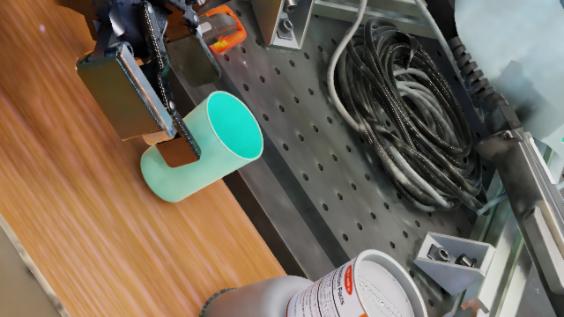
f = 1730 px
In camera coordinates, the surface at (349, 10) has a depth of 1361 mm.
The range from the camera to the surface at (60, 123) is 1049 mm.
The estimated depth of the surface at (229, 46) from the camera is 1211 mm.
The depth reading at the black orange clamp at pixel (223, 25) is 1173 mm.
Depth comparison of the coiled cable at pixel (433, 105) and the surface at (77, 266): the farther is the coiled cable at pixel (433, 105).
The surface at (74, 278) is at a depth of 987 mm.
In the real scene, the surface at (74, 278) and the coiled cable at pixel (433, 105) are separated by 475 mm, point to point.
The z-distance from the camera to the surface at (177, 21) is 1061 mm.
